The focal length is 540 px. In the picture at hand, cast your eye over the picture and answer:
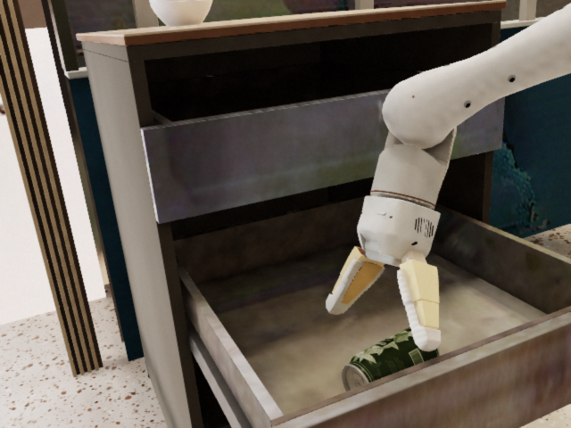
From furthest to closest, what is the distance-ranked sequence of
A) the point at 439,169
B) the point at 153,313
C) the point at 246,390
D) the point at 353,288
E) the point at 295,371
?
the point at 153,313, the point at 295,371, the point at 353,288, the point at 439,169, the point at 246,390

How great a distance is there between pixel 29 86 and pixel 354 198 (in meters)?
0.757

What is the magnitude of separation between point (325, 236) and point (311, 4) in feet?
2.491

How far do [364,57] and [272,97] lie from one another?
234 mm

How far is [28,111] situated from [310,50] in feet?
2.239

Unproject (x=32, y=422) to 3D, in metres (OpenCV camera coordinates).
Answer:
(-0.602, 0.496, 1.296)

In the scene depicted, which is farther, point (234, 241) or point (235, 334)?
point (234, 241)

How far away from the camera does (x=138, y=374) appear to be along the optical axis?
1.438 meters

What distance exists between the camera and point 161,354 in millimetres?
1031

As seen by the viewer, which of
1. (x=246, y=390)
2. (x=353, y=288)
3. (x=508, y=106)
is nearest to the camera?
(x=246, y=390)

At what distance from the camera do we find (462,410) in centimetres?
59.8

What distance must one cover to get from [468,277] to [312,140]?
408 mm

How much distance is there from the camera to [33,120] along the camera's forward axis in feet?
4.056

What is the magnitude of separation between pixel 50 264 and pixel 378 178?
99.4 cm

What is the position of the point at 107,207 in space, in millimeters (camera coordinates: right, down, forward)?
(-442, -17, 1352)

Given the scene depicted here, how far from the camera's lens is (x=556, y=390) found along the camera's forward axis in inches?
26.11

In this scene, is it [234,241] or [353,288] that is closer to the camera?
[353,288]

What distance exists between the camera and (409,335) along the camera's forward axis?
69.4 cm

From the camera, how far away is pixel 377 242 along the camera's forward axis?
2.090 ft

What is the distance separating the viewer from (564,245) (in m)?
1.961

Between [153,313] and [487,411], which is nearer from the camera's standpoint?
[487,411]

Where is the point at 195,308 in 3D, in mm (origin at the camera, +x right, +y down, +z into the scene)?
(-126, 132, 763)

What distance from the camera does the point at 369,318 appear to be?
861 millimetres
